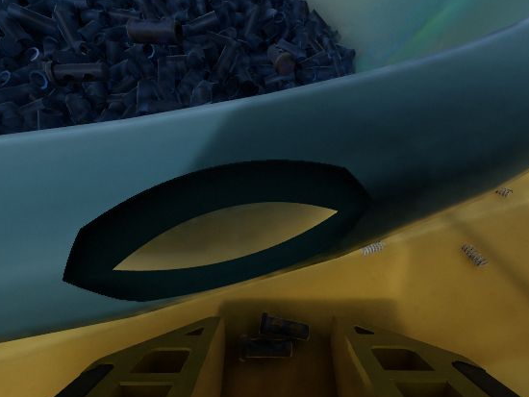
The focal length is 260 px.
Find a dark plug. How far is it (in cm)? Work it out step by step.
Position in the image: (285, 326)
Edge pixels: (260, 322), (309, 331)
Span in pixels = sqrt((309 - 260)^2 + (331 - 322)^2) = 50 px
Physical span: about 1.7 cm
Depth = focal length * physical span / span in pixels = 260 * 1.7 / 50 = 8.8 cm
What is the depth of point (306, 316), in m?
0.095
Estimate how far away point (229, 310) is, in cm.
9.7
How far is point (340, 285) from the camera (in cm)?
10.2
